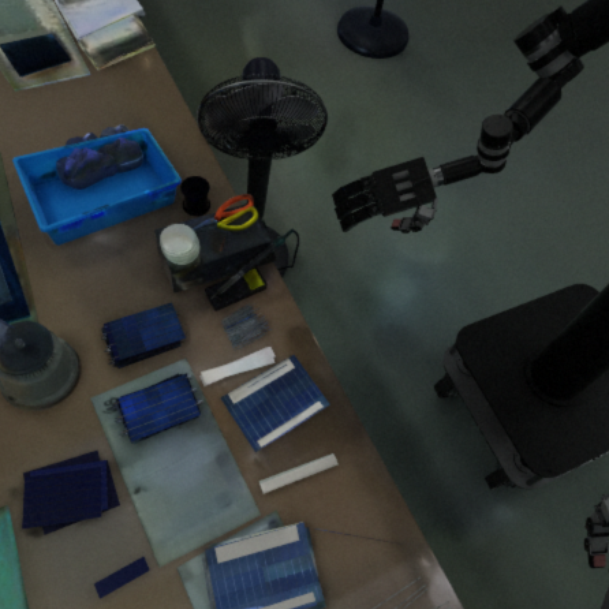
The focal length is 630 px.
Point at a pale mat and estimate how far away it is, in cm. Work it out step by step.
Location: (174, 475)
Edge pixels: (140, 376), (210, 541)
Span in the image = √((210 − 140)² + (541 − 376)²) = 179 px
True span ≈ 40.6 cm
Depth = focal length × true span ÷ span in the image = 630 × 40.6 ÷ 179 = 142.9 cm
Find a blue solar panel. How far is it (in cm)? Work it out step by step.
Location: (279, 406)
Edge pixels: (237, 425), (311, 378)
Span in the image = √((311 − 237)² + (425 − 378)²) = 88 px
True span ≈ 21.0 cm
Depth = focal length × true span ÷ span in the image = 630 × 21.0 ÷ 88 = 150.3 cm
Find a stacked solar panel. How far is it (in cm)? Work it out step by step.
Location: (291, 575)
Edge pixels: (213, 589), (312, 562)
Span in the image = √((312 − 213)² + (589 − 562)²) = 103 px
True span ≈ 20.8 cm
Depth = focal length × true span ÷ span in the image = 630 × 20.8 ÷ 103 = 127.2 cm
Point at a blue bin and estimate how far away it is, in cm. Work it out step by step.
Location: (96, 210)
Edge pixels: (30, 203), (165, 154)
Span in the image = √((165 − 30)² + (203 − 154)²) = 144 px
True span ≈ 36.8 cm
Depth = focal length × true span ÷ span in the image = 630 × 36.8 ÷ 144 = 161.0 cm
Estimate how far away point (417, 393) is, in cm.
236.3
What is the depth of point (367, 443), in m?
1.471
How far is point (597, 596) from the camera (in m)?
2.072
